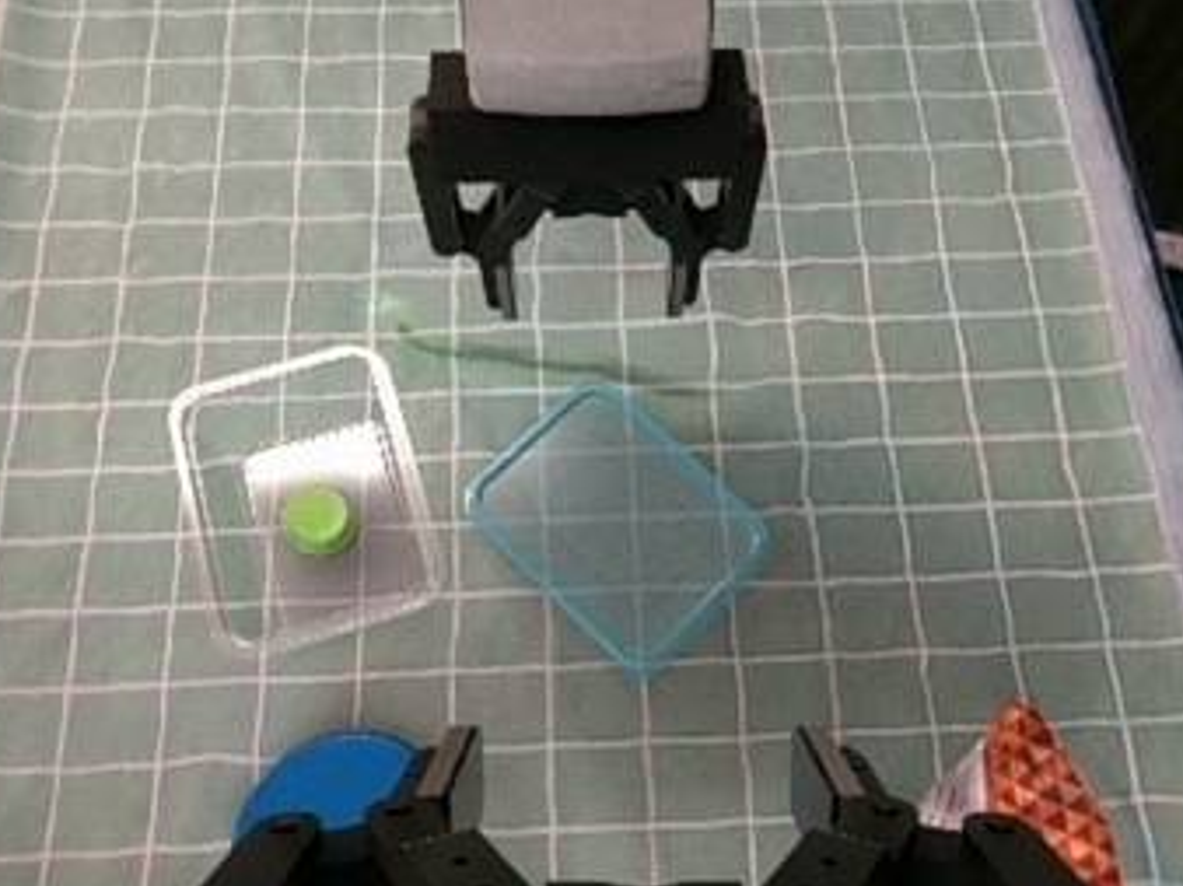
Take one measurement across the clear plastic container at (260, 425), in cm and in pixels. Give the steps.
Real span ≈ 10.7 cm
Edge pixels: (189, 532), (418, 469)
Span in the image = sqrt((418 - 189)^2 + (532 - 469)^2) = 238 px
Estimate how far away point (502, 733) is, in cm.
43.6
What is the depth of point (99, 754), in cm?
43.0
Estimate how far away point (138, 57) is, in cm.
55.0
